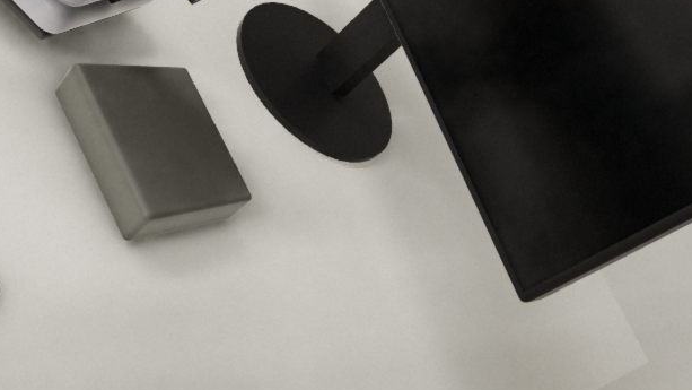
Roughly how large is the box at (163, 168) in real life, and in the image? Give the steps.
Real size ≈ 12.5 cm
Edge pixels: (115, 64), (191, 227)
Apparent size = √((191 − 115)² + (227 − 64)²) = 180 px
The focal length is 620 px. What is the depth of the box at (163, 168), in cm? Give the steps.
Depth = focal length × real size ÷ apparent size = 620 × 12.5 ÷ 180 = 43.1 cm
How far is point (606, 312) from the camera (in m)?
0.912
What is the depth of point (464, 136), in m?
0.510
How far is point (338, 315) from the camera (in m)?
0.515
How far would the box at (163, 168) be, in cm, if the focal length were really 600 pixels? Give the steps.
Depth = focal length × real size ÷ apparent size = 600 × 12.5 ÷ 180 = 41.7 cm
